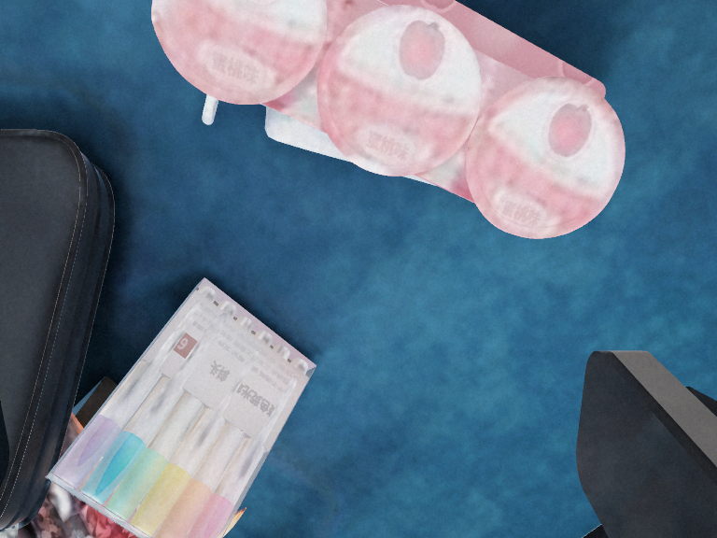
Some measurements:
The image puts pixel (704, 361) at a depth of 16.2 inches.
The image puts pixel (183, 115) at a depth of 14.0 inches.
Along the camera's viewing axis, pixel (308, 432) is 16.7 inches out.
